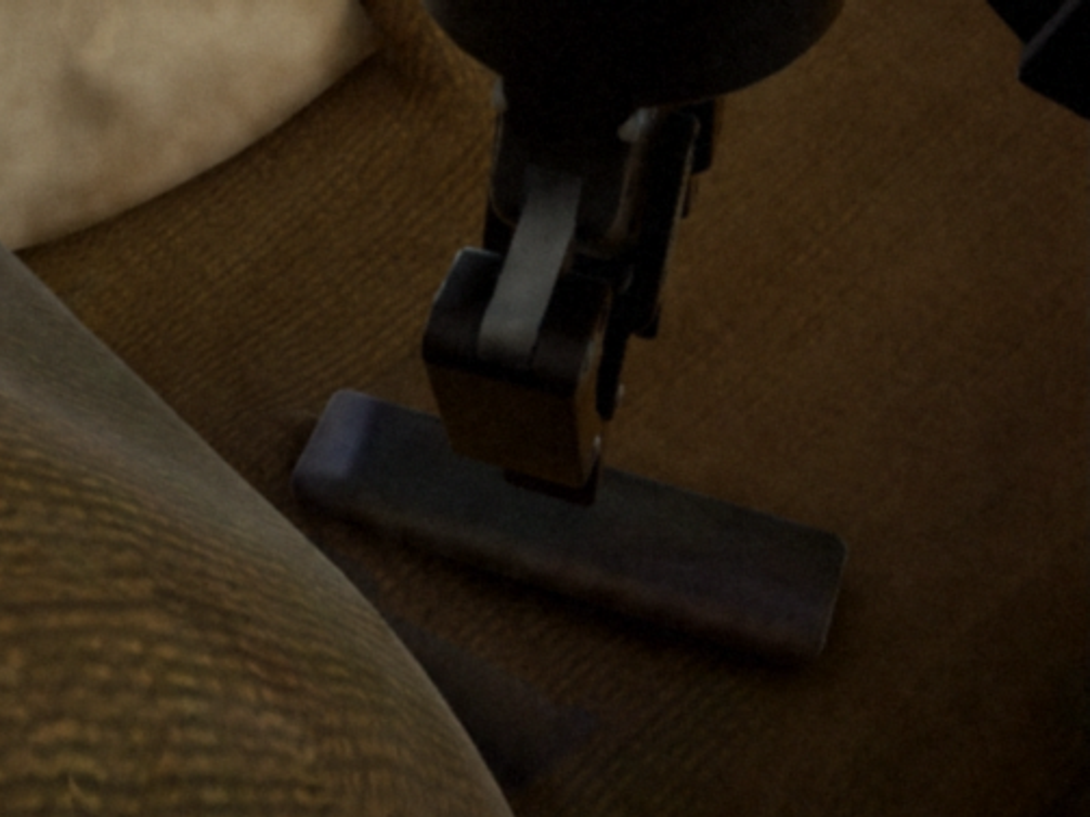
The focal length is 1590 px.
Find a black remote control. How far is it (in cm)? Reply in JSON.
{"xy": [607, 547], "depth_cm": 42.3}
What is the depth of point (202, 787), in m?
0.177
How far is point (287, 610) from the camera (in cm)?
22.5
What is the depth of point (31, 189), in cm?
51.0
